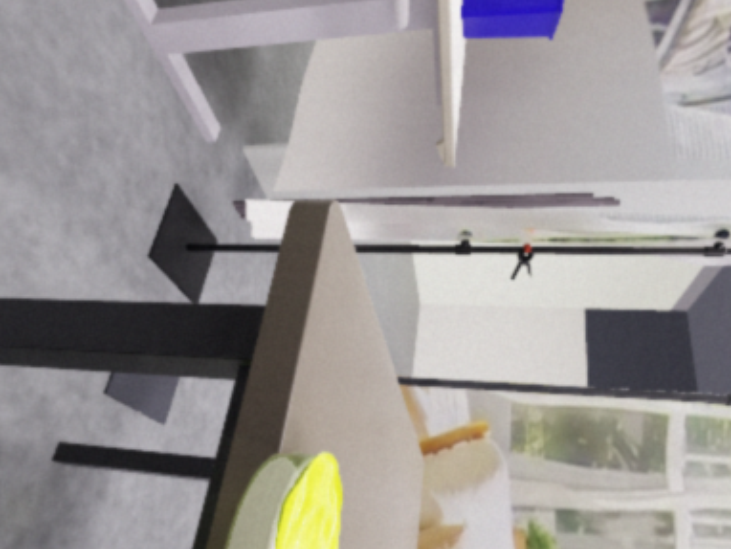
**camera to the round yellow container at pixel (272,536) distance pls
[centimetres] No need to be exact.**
15 cm, roughly.

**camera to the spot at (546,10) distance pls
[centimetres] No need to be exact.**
135 cm, roughly.

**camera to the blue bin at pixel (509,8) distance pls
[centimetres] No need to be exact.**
137 cm, roughly.

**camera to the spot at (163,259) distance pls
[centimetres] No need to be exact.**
130 cm, roughly.

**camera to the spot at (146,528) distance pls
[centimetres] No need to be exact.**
115 cm, roughly.

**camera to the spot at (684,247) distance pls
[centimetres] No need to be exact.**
113 cm, roughly.

